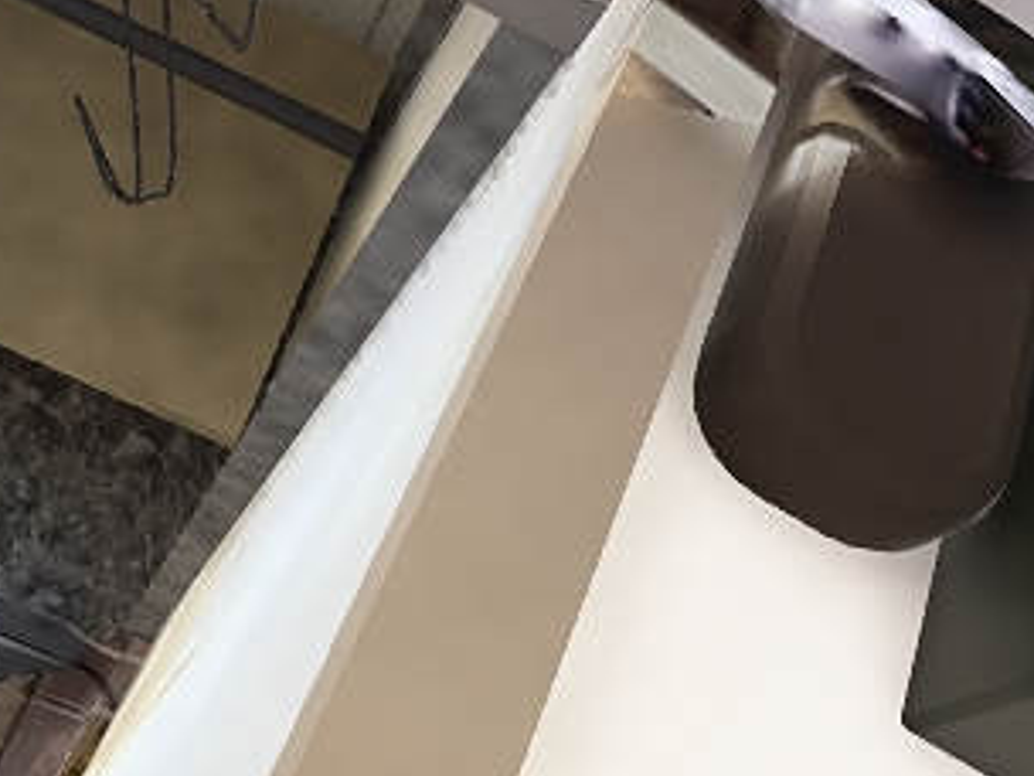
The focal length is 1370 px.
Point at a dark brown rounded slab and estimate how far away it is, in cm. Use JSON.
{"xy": [879, 437], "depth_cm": 37.6}
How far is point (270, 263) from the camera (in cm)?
128.5
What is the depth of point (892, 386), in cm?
38.5
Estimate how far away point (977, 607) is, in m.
0.39
